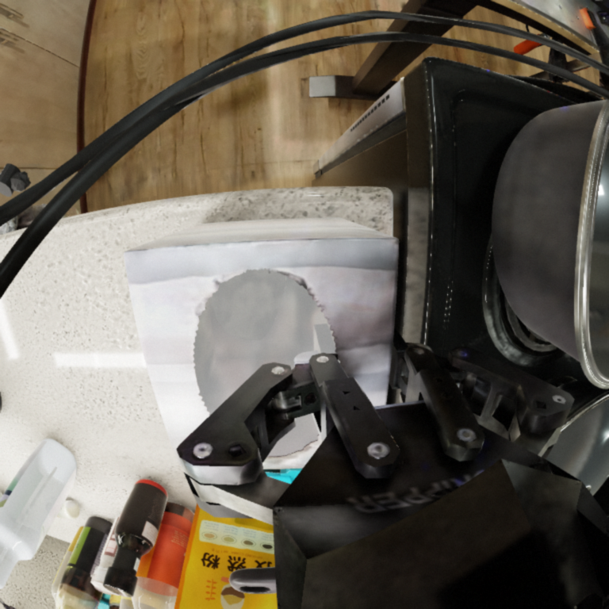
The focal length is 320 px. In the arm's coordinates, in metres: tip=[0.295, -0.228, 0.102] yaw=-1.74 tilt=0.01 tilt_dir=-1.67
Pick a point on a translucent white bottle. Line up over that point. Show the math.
Translucent white bottle: at (37, 476)
Where the gripper would land: (328, 291)
Error right in the picture: about -0.348 m
Error up in the picture: about -0.181 m
Picture right, in the arm's axes = (cos(yaw), sin(yaw)) = (cos(-1.74), sin(-1.74)) = (-0.168, -0.986)
Picture up, in the arm's axes = (-sin(yaw), cos(yaw)) = (0.986, -0.168)
Move = error right * picture right + error up * picture up = -0.348 * (-0.168, -0.986) + (-0.181) * (0.986, -0.168) = (-0.120, 0.374) m
New position = tip + move = (0.295, -0.228) + (-0.120, 0.374) = (0.175, 0.146) m
Distance to move = sqrt((-0.120)^2 + 0.374^2) = 0.393 m
Already lined up (within 0.02 m)? 0.393 >= 0.02, so no
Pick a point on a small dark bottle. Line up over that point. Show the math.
Small dark bottle: at (128, 528)
Where the gripper would land: (328, 291)
Error right in the picture: about -0.228 m
Error up in the picture: about -0.228 m
Picture right, in the arm's axes = (cos(yaw), sin(yaw)) = (cos(-1.74), sin(-1.74)) = (-0.168, -0.986)
Picture up, in the arm's axes = (-sin(yaw), cos(yaw)) = (0.986, -0.168)
Move = error right * picture right + error up * picture up = -0.228 * (-0.168, -0.986) + (-0.228) * (0.986, -0.168) = (-0.187, 0.263) m
New position = tip + move = (0.295, -0.228) + (-0.187, 0.263) = (0.108, 0.035) m
Distance to move = sqrt((-0.187)^2 + 0.263^2) = 0.323 m
Already lined up (within 0.02 m)? 0.323 >= 0.02, so no
